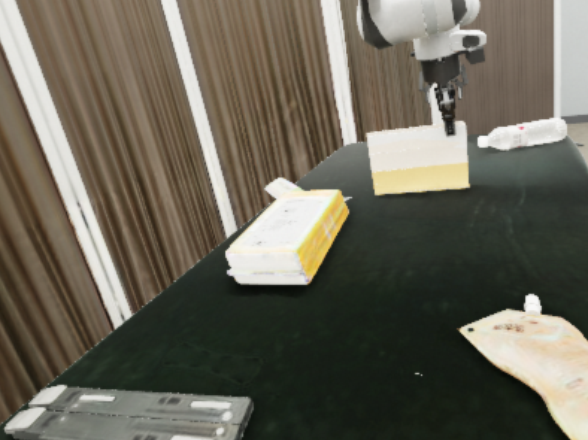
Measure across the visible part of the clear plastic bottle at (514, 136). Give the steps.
Real span ≈ 20.9 cm
Endpoints: (486, 141), (566, 127)
Span in pixels = sqrt((566 - 486)^2 + (141 - 127)^2) = 81 px
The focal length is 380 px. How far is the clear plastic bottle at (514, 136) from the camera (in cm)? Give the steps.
Depth = focal length * real span / span in pixels = 380 * 20.9 / 81 = 98.0 cm
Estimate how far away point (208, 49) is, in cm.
136.1
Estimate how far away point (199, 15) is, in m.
1.33
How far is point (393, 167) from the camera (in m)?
0.88
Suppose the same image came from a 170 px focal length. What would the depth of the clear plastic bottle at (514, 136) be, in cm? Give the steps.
Depth = focal length * real span / span in pixels = 170 * 20.9 / 81 = 43.9 cm
